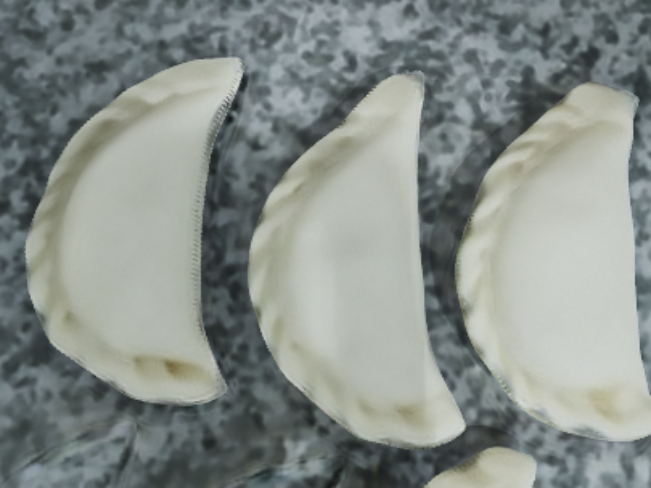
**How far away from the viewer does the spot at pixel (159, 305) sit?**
0.159 metres

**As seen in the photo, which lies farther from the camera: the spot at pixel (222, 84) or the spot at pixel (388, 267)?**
the spot at pixel (222, 84)

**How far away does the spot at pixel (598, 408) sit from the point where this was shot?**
0.153 metres

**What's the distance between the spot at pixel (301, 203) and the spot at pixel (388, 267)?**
0.033 metres

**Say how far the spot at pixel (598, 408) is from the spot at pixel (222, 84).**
0.141 metres

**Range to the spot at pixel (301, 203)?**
0.168 metres

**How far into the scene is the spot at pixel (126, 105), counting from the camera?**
0.175 metres

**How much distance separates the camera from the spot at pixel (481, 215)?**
0.159 metres

